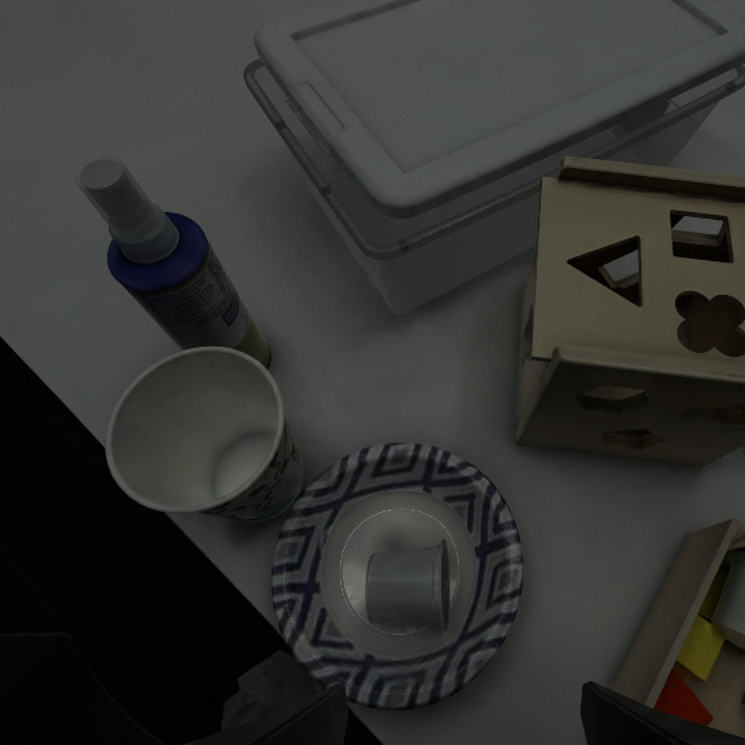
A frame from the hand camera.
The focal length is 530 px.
Taken left-right from the claw, the spot at pixel [696, 631] is located 14.1 cm to the right.
In the photo, the wooden shape sorter cube at [664, 389] is found to the right of the gripper.
The gray cylinder at [391, 580] sits 17.3 cm from the gripper's fingertips.
I can touch the spot at pixel [185, 247] with my fingertips by moving 14.5 cm to the left, 9.6 cm up and 18.3 cm forward.
Relative to my fingers, the paper cup at [224, 410] is on my left.
